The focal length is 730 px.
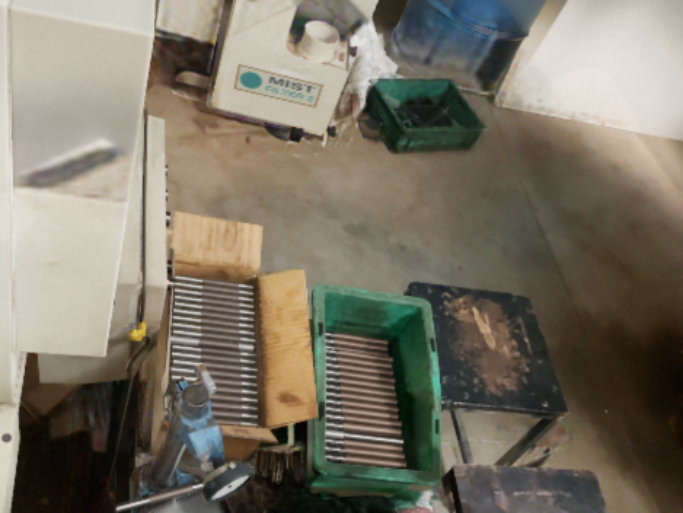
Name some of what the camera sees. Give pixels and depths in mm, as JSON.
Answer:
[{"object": "green crate", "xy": [425, 446], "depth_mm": 1086}, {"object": "black stool", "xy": [494, 379], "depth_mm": 1513}, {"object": "brown cardboard box", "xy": [284, 367], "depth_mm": 1064}]

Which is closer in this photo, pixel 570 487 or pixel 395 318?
pixel 395 318

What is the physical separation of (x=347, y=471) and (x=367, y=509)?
11.3cm

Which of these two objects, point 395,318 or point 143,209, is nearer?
point 143,209

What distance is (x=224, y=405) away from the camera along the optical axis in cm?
103.7

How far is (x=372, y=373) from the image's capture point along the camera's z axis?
119.0cm

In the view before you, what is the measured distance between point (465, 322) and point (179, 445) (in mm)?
855

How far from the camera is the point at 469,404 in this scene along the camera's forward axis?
4.730 ft

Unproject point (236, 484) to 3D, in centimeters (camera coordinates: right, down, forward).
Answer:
(-11.7, 25.4, 79.4)

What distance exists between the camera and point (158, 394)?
105.4cm

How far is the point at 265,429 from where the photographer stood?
3.295 ft

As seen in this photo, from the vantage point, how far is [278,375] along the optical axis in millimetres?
1059

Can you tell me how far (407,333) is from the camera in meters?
1.219

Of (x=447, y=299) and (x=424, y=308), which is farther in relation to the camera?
(x=447, y=299)

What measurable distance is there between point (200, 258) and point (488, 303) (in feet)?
2.486

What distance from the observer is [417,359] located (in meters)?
1.170

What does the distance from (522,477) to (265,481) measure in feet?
1.806

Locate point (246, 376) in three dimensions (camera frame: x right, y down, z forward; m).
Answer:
(-0.143, 0.182, 1.083)
